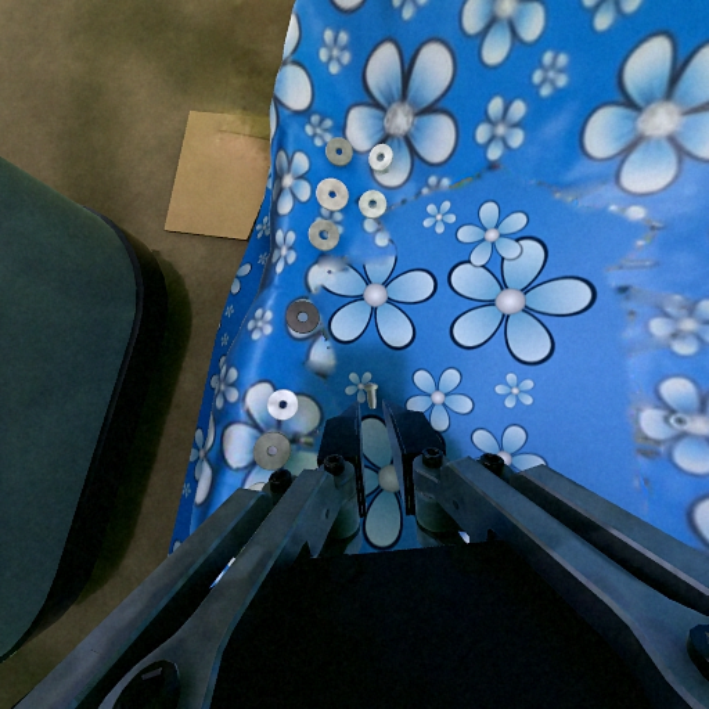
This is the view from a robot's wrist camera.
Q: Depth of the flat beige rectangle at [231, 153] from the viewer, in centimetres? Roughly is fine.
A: About 46 centimetres.
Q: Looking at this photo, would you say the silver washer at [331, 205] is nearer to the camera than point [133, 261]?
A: Yes.
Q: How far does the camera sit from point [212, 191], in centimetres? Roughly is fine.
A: About 45 centimetres.
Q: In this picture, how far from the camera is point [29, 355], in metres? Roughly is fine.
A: About 0.23 metres.
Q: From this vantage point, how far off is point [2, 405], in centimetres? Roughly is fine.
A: About 22 centimetres.
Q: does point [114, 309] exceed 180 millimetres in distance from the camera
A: Yes.
